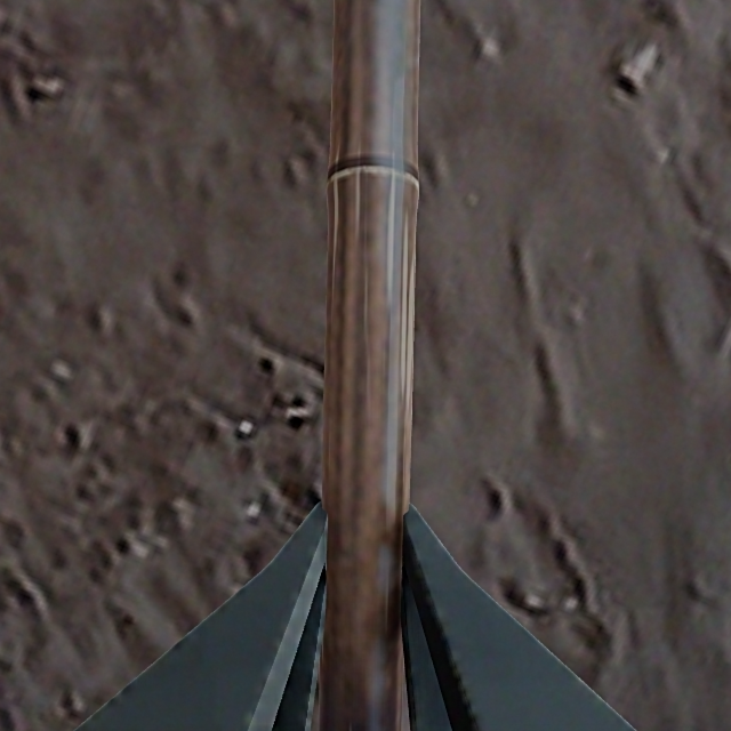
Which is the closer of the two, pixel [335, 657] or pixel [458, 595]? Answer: pixel [458, 595]
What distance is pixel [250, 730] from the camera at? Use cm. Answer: approx. 4.1 centimeters
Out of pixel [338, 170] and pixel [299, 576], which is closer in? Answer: pixel [299, 576]
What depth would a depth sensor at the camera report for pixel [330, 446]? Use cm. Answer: approx. 9.3 centimeters
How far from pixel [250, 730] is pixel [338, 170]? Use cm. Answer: approx. 9.5 centimeters
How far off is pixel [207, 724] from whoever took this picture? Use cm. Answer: approx. 4.0 centimeters
